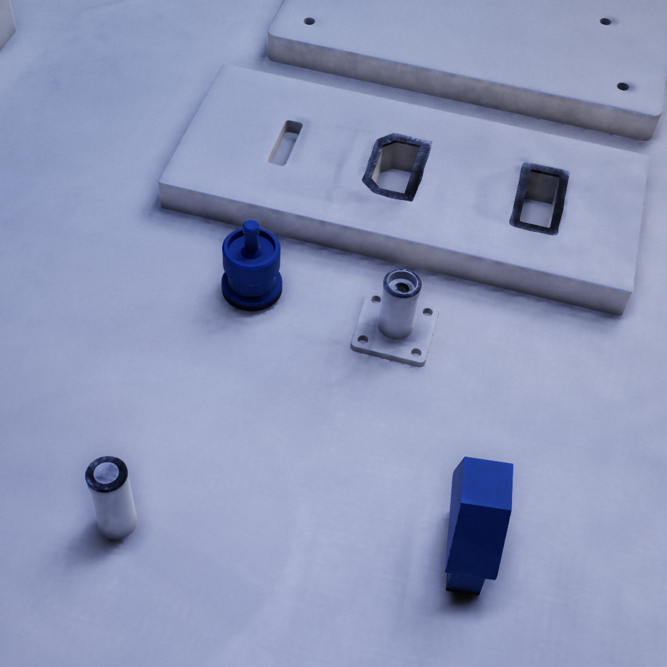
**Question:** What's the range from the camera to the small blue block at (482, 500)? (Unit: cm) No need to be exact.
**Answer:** Estimated at 18 cm.

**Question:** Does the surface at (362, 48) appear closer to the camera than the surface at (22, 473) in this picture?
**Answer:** no

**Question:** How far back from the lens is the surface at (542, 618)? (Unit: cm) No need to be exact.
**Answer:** Estimated at 20 cm.

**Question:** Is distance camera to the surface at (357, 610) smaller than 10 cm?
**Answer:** no

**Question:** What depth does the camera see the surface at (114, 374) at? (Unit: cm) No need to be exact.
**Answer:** It's about 23 cm away.

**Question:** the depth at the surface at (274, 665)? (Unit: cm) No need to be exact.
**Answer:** Roughly 19 cm.

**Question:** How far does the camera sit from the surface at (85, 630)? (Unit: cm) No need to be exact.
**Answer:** Somewhere near 19 cm.

